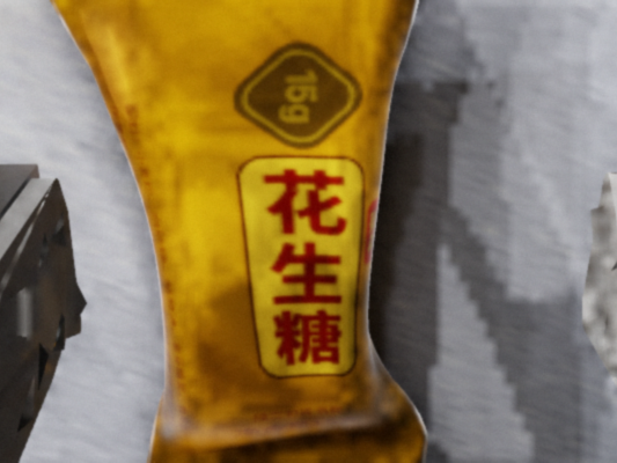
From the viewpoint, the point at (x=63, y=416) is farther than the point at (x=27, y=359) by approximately 0.07 meters.
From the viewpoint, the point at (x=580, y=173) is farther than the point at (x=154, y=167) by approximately 0.02 meters.
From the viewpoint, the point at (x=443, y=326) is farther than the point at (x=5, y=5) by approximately 0.02 meters.
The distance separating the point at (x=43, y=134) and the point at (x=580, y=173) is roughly 0.07 meters.
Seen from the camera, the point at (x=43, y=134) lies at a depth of 0.11 meters.
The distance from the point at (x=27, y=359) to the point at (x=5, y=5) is 0.06 meters.
